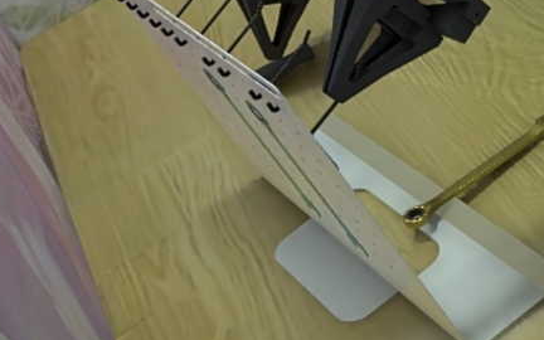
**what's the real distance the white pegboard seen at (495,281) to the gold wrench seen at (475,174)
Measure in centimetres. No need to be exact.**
about 12 centimeters

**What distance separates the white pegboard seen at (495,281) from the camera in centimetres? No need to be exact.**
about 102 centimeters

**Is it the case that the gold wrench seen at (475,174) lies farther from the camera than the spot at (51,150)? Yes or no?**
no

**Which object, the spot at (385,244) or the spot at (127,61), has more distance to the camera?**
the spot at (127,61)

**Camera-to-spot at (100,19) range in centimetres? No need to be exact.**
about 170 centimeters

